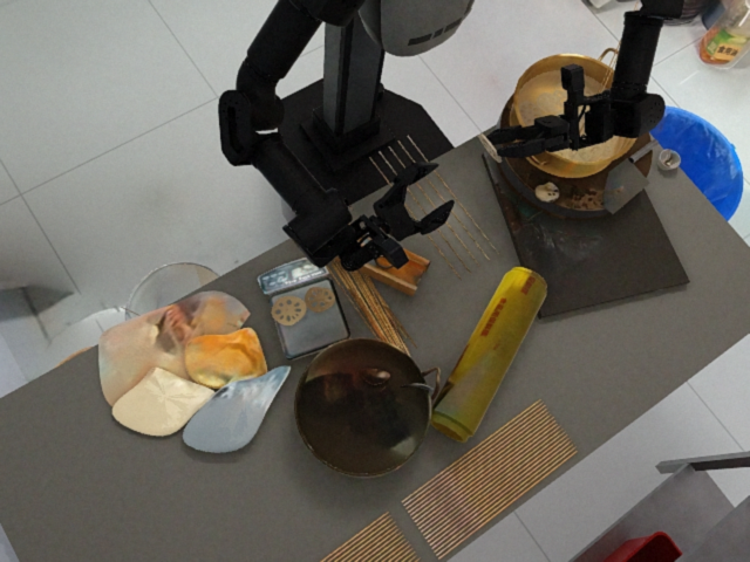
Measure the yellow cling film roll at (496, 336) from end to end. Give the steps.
True size ≈ 41.9 cm
Edges: (445, 435), (531, 270)
Size in pixels = √((531 - 445)² + (435 - 270)²) = 186 px
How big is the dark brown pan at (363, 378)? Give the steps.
True size ≈ 29.3 cm
Edges: (331, 469), (393, 345)
Size in pixels = √((393 - 331)² + (469 - 345)²) = 139 px
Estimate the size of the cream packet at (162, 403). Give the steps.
True size ≈ 13.5 cm
Edges: (140, 381), (184, 424)
Size in pixels = √((184 - 140)² + (424 - 381)²) = 62 px
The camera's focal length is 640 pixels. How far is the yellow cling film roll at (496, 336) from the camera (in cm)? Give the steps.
Depth = focal length · true size / size in pixels = 640 · 41.9 / 186 = 144.2 cm
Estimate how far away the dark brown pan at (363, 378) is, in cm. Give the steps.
Depth = focal length · true size / size in pixels = 640 · 29.3 / 139 = 134.9 cm
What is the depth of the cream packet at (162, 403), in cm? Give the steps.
Depth = focal length · true size / size in pixels = 640 · 13.5 / 62 = 139.4 cm
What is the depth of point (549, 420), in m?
1.466
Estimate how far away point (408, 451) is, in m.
1.366
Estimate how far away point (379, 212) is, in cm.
129.1
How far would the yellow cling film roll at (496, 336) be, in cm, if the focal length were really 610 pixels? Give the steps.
Depth = focal length · true size / size in pixels = 610 · 41.9 / 186 = 137.4 cm
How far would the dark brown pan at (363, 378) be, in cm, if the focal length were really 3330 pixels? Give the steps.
Depth = focal length · true size / size in pixels = 3330 · 29.3 / 139 = 701.9 cm
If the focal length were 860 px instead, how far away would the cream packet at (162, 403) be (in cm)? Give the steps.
Depth = focal length · true size / size in pixels = 860 · 13.5 / 62 = 187.3 cm
